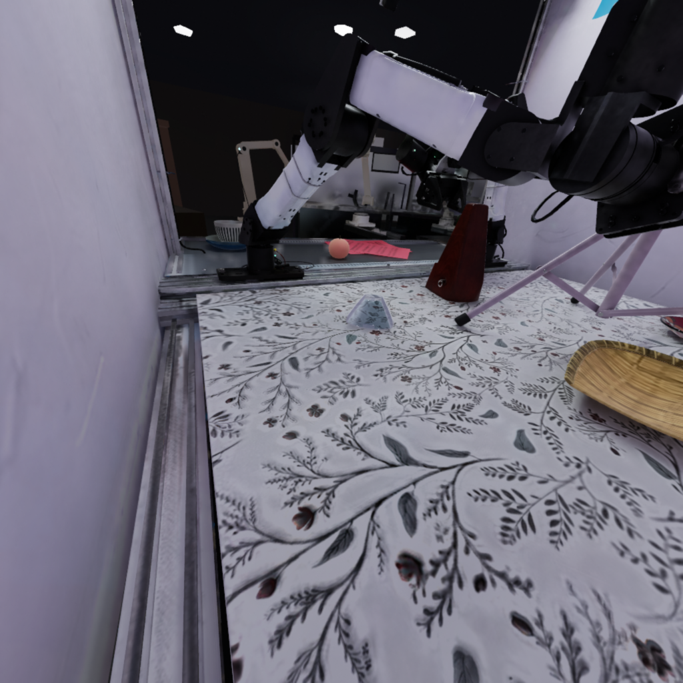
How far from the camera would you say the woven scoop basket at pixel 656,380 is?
The woven scoop basket at pixel 656,380 sits about 36.4cm away.
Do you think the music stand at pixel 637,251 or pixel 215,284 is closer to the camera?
The nearer one is the music stand at pixel 637,251.
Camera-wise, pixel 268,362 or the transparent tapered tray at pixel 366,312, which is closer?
Pixel 268,362 is closest.
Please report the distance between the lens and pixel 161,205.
The depth is 69.4cm.
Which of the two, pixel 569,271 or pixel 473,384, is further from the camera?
Pixel 569,271, by depth.
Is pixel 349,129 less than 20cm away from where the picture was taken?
no
